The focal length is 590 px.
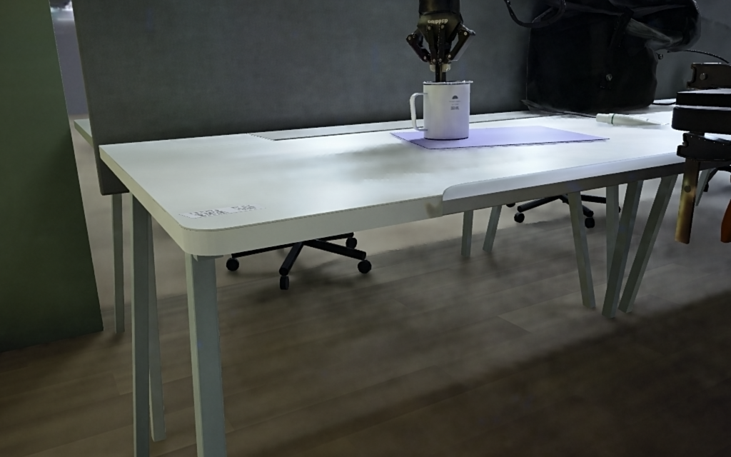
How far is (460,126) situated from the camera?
3.492 ft

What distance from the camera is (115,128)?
3.915ft

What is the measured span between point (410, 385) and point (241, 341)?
0.61 meters

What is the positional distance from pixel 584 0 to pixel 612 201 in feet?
2.98

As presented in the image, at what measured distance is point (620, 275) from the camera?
1950 mm

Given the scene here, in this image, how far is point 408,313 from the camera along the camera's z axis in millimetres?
2105

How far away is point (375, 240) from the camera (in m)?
2.99

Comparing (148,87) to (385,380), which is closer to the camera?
(148,87)

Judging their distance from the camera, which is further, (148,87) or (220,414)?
(148,87)

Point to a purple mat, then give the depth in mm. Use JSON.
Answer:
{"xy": [510, 134], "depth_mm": 1126}

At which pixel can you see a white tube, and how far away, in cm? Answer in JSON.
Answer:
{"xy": [640, 121], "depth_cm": 120.8}

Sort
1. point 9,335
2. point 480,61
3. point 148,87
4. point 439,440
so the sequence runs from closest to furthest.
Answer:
point 148,87
point 439,440
point 480,61
point 9,335

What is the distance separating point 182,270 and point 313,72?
1.55m

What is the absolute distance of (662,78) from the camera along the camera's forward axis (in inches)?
76.94

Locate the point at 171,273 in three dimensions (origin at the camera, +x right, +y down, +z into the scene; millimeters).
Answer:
(-853, 199, 2594)

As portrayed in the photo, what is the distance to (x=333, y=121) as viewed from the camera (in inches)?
55.88

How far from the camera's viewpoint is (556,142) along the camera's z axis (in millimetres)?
1022

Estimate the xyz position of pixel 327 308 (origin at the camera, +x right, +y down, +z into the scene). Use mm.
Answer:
(-141, 294, 2175)

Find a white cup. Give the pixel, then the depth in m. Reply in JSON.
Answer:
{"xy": [449, 103], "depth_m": 1.048}

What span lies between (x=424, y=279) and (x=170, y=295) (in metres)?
1.02
